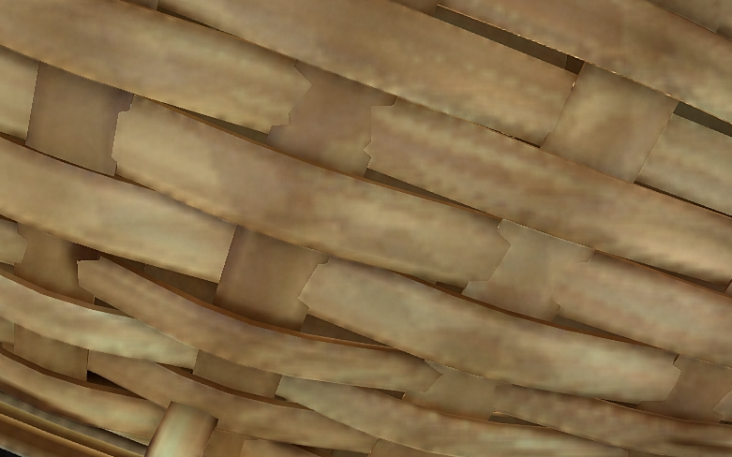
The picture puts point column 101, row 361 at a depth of four centimetres.
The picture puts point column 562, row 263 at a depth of four centimetres.
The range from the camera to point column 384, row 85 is three centimetres.
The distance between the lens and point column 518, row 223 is four centimetres.
